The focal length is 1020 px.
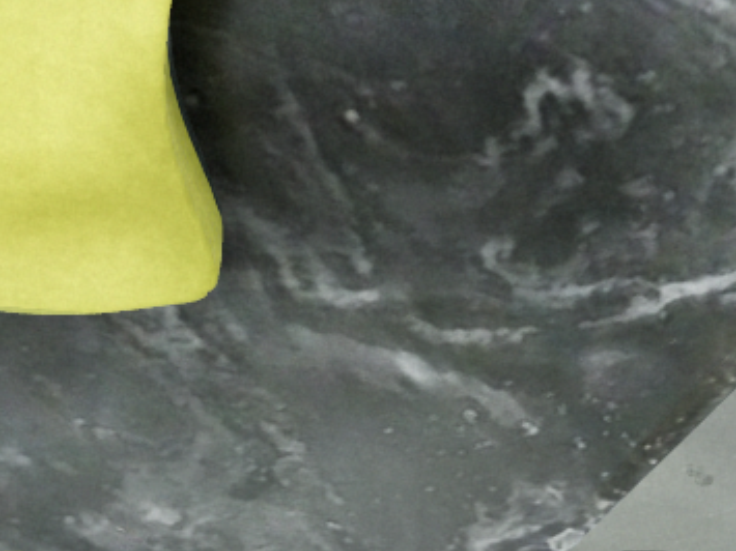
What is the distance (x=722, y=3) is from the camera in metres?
0.186

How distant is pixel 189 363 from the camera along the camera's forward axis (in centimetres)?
24.1

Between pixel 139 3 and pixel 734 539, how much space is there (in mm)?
446

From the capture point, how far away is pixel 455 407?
0.817 ft

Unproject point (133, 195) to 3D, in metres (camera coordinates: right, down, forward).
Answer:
(-0.041, -0.014, 0.177)

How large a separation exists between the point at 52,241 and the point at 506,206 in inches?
3.60

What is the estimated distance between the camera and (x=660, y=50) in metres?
0.192

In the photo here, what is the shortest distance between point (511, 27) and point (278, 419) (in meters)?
0.114

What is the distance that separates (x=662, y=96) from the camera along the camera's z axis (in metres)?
0.198

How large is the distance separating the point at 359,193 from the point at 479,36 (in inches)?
1.62

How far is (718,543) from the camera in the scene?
50.8 cm

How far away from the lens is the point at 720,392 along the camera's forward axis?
24.5cm

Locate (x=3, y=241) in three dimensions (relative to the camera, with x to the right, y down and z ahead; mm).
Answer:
(-67, -6, 183)

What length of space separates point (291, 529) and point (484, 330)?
87 mm

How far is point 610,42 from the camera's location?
0.626 feet

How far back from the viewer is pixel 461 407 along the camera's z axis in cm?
24.9

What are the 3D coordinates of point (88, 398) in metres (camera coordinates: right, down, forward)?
(-0.069, 0.031, 0.248)
